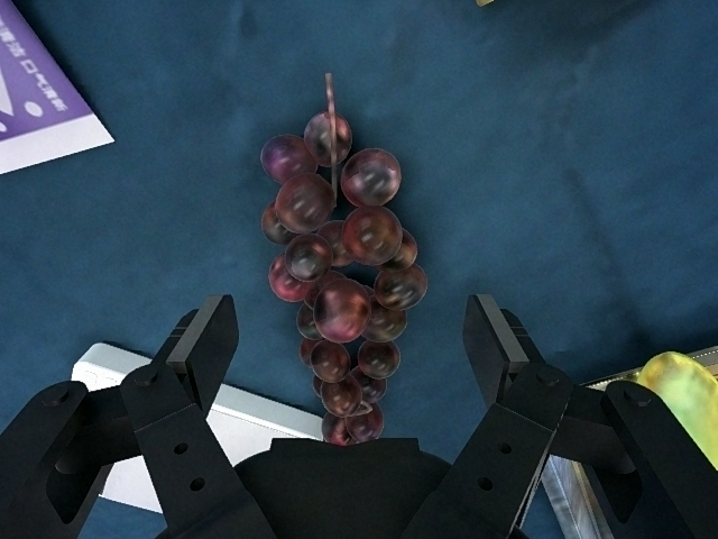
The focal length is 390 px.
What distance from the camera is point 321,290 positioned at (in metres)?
0.147

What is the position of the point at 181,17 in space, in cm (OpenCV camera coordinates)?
(-5.8, -8.3, 12.8)

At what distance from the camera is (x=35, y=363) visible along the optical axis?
201mm

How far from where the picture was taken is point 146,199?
158mm

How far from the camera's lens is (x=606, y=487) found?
0.092 metres

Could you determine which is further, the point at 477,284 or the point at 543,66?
the point at 477,284

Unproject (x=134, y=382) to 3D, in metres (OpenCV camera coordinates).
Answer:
(-0.055, 0.027, 0.095)

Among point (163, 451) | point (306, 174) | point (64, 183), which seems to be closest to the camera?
point (163, 451)

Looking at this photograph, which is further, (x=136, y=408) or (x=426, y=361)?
(x=426, y=361)

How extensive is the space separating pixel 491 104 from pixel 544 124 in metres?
0.021

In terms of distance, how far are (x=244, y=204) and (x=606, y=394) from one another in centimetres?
13.6

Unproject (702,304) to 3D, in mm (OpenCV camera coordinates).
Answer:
(158, 16, 180)

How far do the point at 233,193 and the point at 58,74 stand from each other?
0.067m

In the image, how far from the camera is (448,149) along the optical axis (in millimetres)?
148

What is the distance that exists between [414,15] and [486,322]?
0.332 feet

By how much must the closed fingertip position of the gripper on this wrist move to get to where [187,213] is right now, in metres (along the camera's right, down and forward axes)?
(-0.067, -0.037, 0.016)

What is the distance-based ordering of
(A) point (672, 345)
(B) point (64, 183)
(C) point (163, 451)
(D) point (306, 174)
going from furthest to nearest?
(A) point (672, 345) > (B) point (64, 183) > (D) point (306, 174) > (C) point (163, 451)

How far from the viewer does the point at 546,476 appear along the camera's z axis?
0.213m

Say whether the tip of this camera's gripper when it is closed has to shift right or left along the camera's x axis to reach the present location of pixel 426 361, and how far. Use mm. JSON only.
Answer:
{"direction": "right", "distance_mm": 37}

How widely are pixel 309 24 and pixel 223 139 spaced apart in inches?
1.98

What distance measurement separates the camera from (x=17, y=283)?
17.8 centimetres

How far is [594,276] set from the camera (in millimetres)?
174

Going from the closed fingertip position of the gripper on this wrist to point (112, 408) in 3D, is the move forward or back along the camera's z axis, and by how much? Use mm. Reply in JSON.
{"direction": "back", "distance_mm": 51}

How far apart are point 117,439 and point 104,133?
11.0cm

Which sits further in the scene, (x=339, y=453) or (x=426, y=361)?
(x=426, y=361)

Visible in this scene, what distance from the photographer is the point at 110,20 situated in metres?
0.129

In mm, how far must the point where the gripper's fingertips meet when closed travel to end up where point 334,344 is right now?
28
